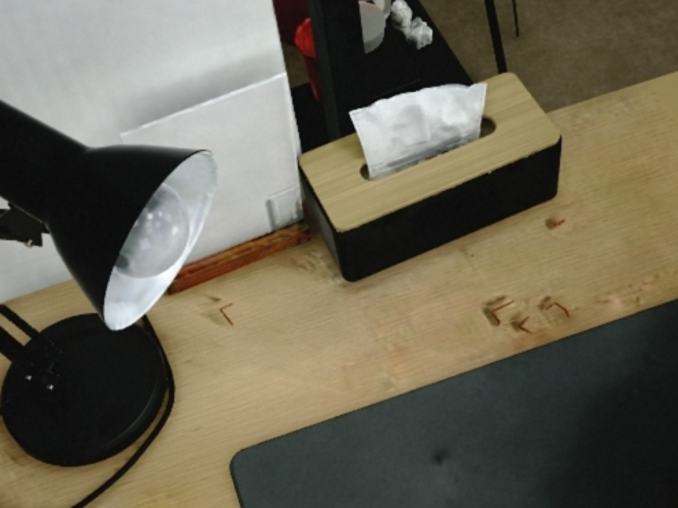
Is it point (357, 187) or point (169, 221) that's farther from the camera?
[A] point (357, 187)
[B] point (169, 221)
Answer:
[A]
Please report the distance between the lens and point (264, 135).
[A] 40.2 inches
[B] 63.2 inches
Answer:
[A]
Has the tissue box at (522, 118) got more than 60 inches of space between it and the camera?
[A] No
[B] Yes
Answer:
[A]
